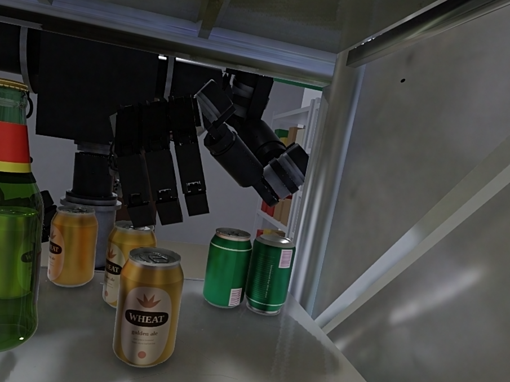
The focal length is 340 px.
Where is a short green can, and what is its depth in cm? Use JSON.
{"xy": [271, 290], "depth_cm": 50.5}
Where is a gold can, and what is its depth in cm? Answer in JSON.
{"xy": [71, 230], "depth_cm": 48.6}
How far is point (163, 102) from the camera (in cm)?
42.5
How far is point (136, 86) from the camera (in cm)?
93.8
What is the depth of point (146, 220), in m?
0.413
